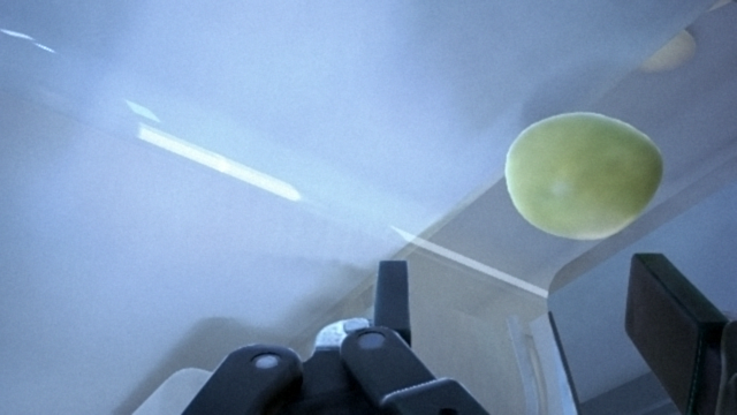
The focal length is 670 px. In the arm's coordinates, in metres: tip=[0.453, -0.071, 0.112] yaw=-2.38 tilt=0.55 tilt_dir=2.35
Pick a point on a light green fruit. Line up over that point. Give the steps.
Light green fruit: at (591, 175)
Going straight down, the gripper lands at: (489, 144)
Gap right in the image ≈ 0.022 m
Gap up in the image ≈ 0.014 m (measured parallel to the ground, though from here the point appears below the landing spot)
Image right, in the arm's axes = (cos(yaw), sin(yaw)) = (cos(-2.38), sin(-2.38)) = (-0.724, -0.690)
Image up, in the arm's axes = (-sin(yaw), cos(yaw)) = (0.690, -0.724)
Move = gap right * image right + gap up * image up = 0.022 * (-0.724, -0.690) + 0.014 * (0.690, -0.724) = (-0.006, -0.025) m
New position = tip + move = (0.453, -0.071) + (-0.006, -0.025) = (0.447, -0.096) m
Distance to move = sqrt((-0.006)^2 + (-0.025)^2) = 0.026 m
Lined up before the move (within 0.02 m)? 0.026 >= 0.02, so no
